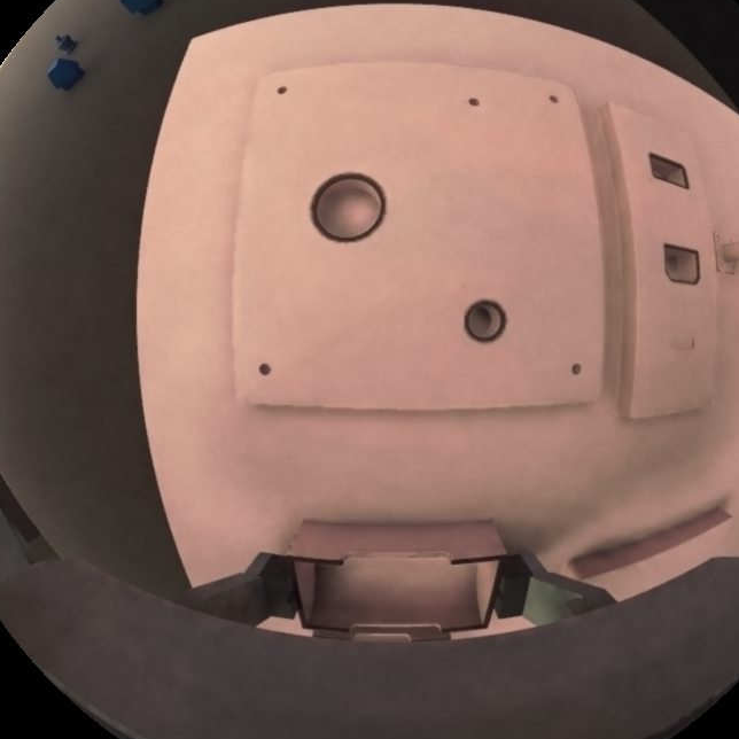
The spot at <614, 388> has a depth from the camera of 0.093 m.
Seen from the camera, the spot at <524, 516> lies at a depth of 0.102 m.
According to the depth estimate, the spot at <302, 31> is 0.080 m from the camera.
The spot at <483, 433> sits 0.098 m from the camera.
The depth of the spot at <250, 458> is 0.106 m.
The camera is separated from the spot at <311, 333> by 0.088 m.
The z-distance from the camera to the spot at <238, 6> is 0.089 m.
